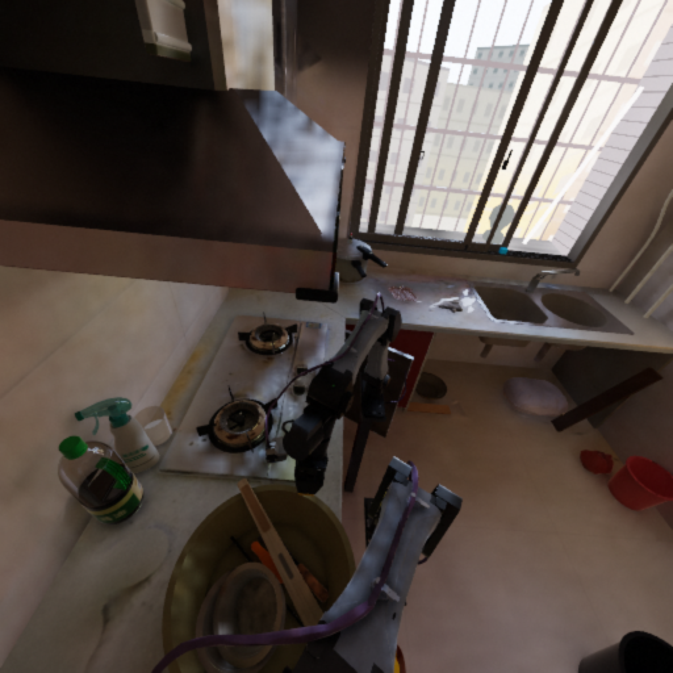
> Determine whether the red bucket @ (640, 487) is located at a distance greater than 90 cm from the camera.
yes
> Determine whether the soy sauce bottle @ (100, 488) is located at a distance greater than 35 cm from the camera.
yes
> Determine whether point (62, 109) is located at a distance greater than 18 cm from the camera.
yes
